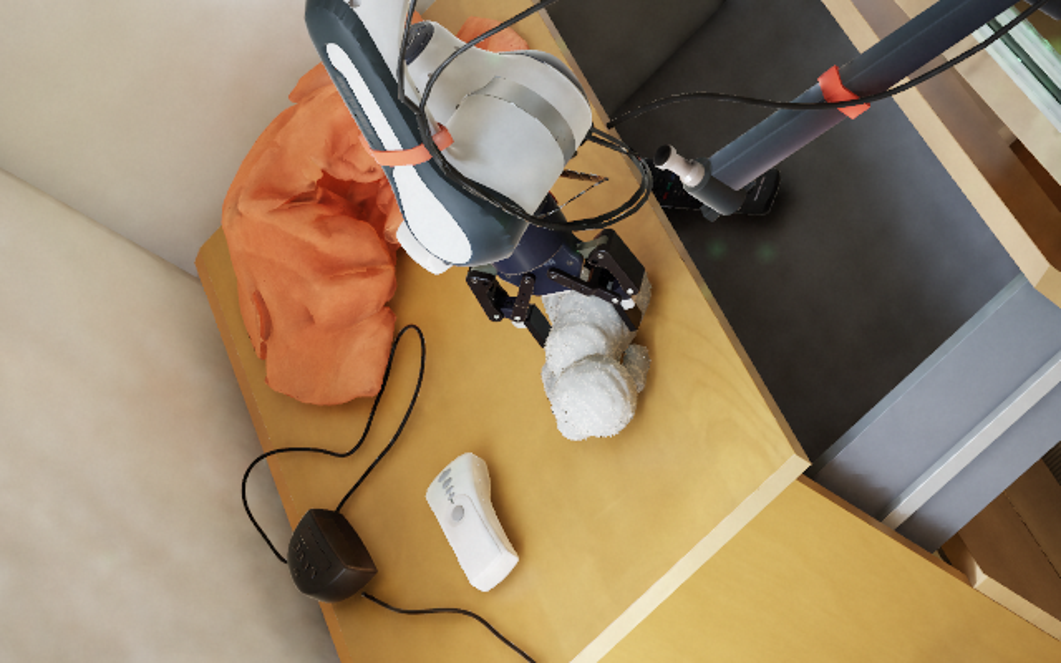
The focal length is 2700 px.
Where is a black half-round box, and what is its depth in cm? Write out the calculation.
Pixel: (322, 544)
Edges: (291, 578), (357, 534)
Size in the image = sqrt((357 - 291)**2 + (578 - 534)**2) = 79 px
True size ~ 7.4 cm
Depth = focal length * true size / size in the image = 2700 * 7.4 / 79 = 252.9 cm
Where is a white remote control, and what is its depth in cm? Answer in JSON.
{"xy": [478, 526], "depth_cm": 234.2}
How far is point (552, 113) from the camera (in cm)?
208.5
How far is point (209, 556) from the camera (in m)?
2.494
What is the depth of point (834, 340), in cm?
252.1
